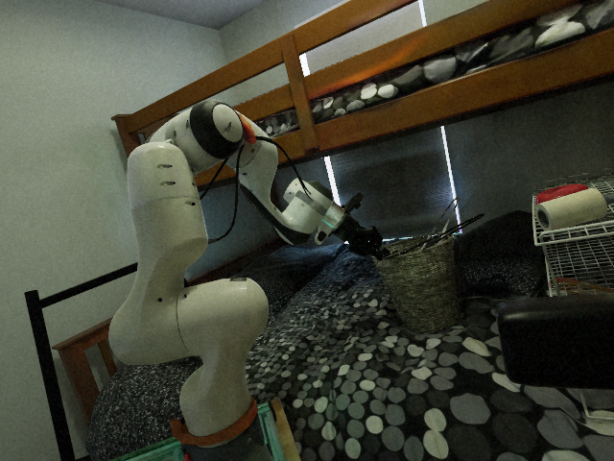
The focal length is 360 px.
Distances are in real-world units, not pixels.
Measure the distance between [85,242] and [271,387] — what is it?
3.899 ft

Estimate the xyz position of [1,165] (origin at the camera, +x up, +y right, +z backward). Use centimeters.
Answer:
(26.1, -123.2, -146.4)

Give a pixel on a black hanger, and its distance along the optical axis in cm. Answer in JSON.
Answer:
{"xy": [472, 219], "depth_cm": 101.5}

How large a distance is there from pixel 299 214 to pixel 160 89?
1.654m

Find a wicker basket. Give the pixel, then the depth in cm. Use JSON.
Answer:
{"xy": [424, 326], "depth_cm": 116.5}

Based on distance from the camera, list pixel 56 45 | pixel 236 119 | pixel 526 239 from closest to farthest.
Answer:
pixel 236 119, pixel 526 239, pixel 56 45

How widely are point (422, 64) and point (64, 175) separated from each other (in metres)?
1.577

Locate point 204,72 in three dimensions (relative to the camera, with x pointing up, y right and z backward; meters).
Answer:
(1.061, -0.687, -2.440)

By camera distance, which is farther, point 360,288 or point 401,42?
point 360,288

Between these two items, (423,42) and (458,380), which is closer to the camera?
(458,380)

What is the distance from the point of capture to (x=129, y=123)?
1.740m

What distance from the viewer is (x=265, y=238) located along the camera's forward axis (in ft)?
9.071

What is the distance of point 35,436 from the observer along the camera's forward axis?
57.29 inches

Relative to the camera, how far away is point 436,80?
101.6cm

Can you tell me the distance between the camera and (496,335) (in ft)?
3.394

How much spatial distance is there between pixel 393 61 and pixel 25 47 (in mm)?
1599

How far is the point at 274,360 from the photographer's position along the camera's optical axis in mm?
1206

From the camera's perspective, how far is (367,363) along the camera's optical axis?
1.033m

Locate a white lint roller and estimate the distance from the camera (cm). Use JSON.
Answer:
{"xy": [583, 205], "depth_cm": 69.7}

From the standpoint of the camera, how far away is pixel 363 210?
7.854 feet
